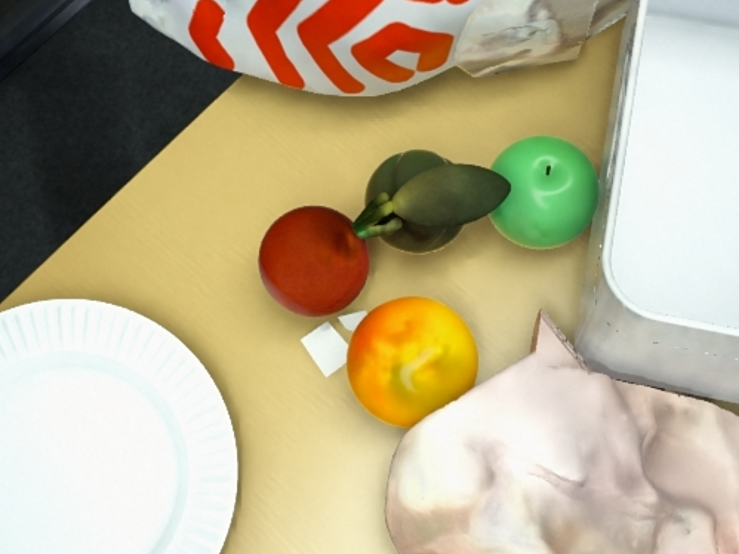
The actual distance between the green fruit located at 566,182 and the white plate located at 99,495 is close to 14.2 inches.
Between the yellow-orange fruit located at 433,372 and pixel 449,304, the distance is 3.4 inches.
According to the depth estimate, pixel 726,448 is 23.1 inches from the camera.
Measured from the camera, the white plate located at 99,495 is 24.4 inches away.
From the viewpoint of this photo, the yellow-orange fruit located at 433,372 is 22.8 inches away.
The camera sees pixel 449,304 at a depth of 25.7 inches.
